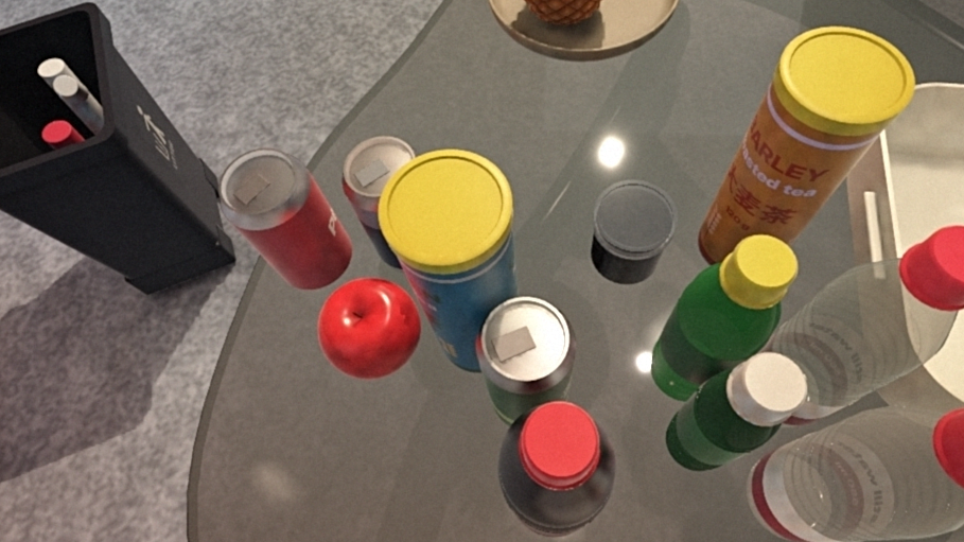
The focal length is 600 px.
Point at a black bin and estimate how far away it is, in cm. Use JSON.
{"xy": [69, 91], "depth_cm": 70.3}
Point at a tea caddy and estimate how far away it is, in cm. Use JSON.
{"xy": [449, 198], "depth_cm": 30.3}
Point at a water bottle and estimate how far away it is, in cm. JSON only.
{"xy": [830, 490], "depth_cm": 29.0}
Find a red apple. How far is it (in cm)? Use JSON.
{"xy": [366, 346], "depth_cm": 40.8}
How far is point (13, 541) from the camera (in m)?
0.798
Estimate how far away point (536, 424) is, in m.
0.232
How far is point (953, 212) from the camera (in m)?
0.493
